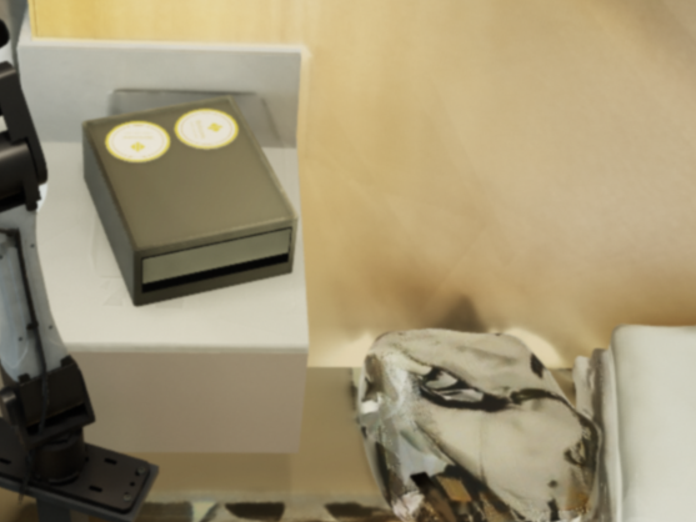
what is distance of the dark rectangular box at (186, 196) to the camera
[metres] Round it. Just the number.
1.6
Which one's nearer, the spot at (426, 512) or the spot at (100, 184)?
spot at (100, 184)
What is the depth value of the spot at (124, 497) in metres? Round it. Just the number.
1.4
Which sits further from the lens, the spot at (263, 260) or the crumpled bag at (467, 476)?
crumpled bag at (467, 476)
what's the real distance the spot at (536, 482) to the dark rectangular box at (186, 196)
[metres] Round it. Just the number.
0.7
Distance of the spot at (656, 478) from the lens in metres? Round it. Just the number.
1.9
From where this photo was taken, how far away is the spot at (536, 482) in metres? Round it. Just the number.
1.9
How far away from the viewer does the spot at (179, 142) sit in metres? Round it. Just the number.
1.6
